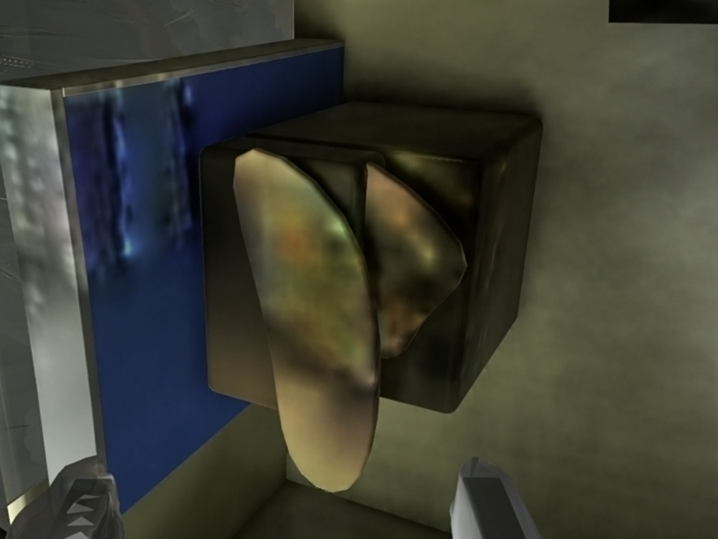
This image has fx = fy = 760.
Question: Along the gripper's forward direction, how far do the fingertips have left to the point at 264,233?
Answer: 68 mm

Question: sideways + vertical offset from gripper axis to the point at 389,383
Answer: right: 31 mm / down: 19 mm

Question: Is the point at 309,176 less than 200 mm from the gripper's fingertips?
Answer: yep

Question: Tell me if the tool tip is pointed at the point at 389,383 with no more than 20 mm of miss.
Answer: nope

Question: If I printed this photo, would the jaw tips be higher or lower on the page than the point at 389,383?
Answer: lower

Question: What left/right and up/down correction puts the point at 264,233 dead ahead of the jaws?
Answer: left: 8 mm / up: 38 mm

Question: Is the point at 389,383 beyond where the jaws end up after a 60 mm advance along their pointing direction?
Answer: yep

